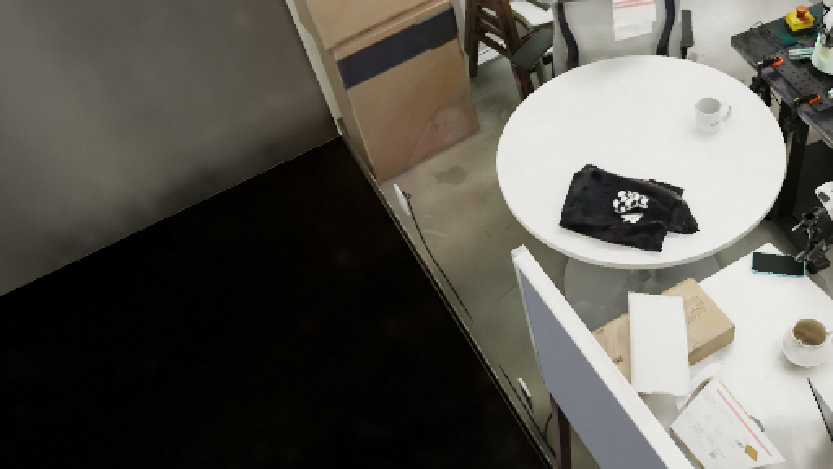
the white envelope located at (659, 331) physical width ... 14 cm
